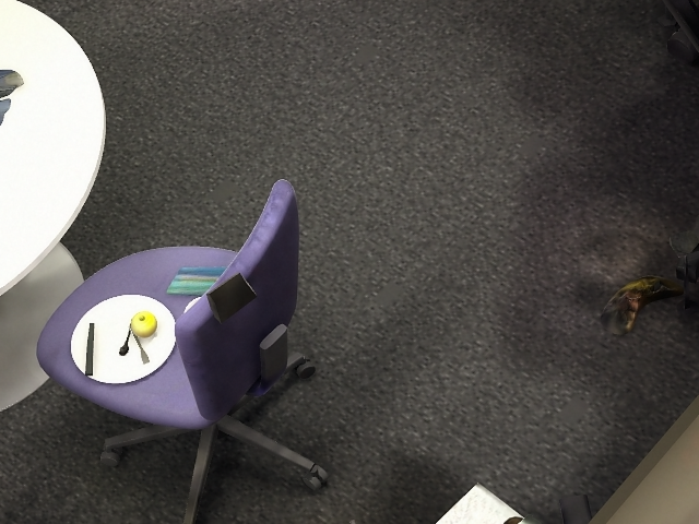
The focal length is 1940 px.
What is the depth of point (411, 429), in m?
5.11
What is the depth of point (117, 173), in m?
5.79
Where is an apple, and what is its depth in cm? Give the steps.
Position in the image: (145, 319)
Opposite edges: (144, 311), (144, 338)
Size in the image = 338 - 311 = 27 px
Real size: about 6.4 cm
Distance = focal length * real size / size in the image = 1940 * 6.4 / 27 = 459.9 cm
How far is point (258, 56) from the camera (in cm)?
598.8
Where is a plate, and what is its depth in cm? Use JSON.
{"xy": [127, 369], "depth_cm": 466.7}
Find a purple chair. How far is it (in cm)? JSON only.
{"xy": [236, 357], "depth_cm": 440.1}
